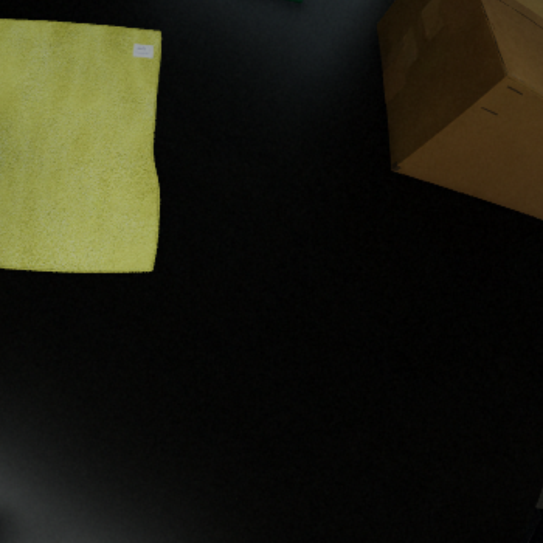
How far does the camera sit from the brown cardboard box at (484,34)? Depth: 46.8 cm.
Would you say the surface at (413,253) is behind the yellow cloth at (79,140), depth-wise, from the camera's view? yes
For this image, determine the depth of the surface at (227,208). I'd estimate 55.3 cm.
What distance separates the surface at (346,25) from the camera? It's roughly 72.5 cm from the lens.
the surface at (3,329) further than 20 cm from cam yes
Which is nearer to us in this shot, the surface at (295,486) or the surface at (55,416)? Looks like the surface at (55,416).
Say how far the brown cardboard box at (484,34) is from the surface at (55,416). Somewhere around 67.8 cm.
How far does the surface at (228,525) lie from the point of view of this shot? The surface at (228,525) sits about 46.9 cm away.
